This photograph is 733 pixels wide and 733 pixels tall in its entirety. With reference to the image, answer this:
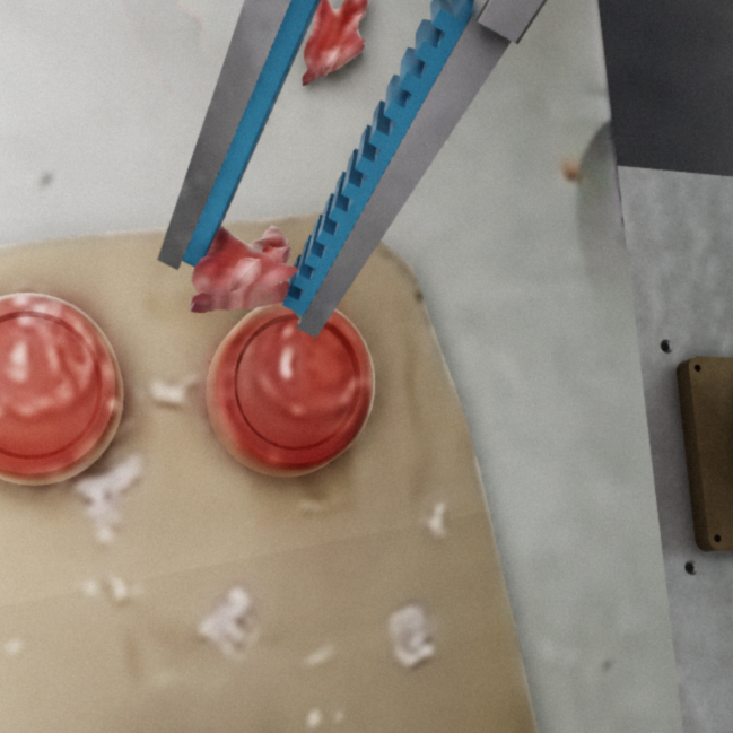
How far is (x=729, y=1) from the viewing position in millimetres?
1512

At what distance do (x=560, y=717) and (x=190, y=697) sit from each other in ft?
0.32

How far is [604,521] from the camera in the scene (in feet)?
0.74

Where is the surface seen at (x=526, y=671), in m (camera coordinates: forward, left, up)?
(0.205, -0.040, -0.079)

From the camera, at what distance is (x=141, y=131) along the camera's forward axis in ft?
0.68

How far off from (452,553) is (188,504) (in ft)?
0.22

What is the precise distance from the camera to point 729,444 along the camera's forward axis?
0.74 m

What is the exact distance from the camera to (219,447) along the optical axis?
0.19 meters

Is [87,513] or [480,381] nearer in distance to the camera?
[87,513]

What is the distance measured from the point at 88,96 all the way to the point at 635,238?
0.66 m

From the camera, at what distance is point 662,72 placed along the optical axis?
142.1cm

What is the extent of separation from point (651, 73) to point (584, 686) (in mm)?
1370

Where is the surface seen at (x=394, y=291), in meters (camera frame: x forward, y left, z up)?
(0.217, -0.006, 0.018)

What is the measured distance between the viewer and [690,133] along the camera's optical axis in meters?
1.41

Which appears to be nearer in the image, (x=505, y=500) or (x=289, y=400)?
(x=289, y=400)

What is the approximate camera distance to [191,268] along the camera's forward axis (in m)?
0.20
